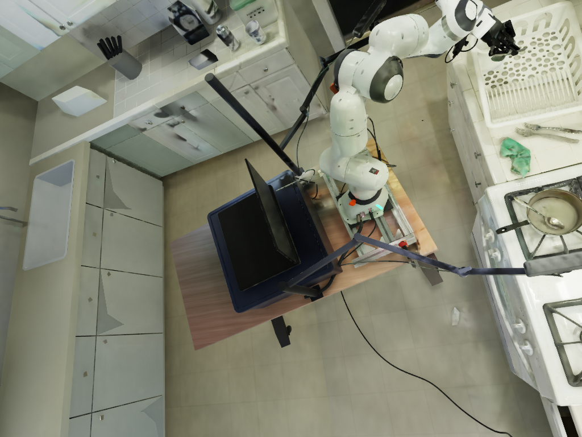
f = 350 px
The distance from the camera to the green cloth at (x=518, y=166) is one hundred twenty-eight centimetres.
The distance from the camera to the white dish rack at (x=484, y=61) is one hundred forty-two centimetres.
The distance from the camera to the stove grate at (x=548, y=316) is one hundred seventeen centimetres.
The distance from the camera to the small pan at (x=570, y=207) is one hundred twenty centimetres.
The distance from the camera to the patterned cup at (x=254, y=30) is one hundred ninety-five centimetres.
The distance from the camera to point (x=470, y=154) is one hundred seventy-seven centimetres.
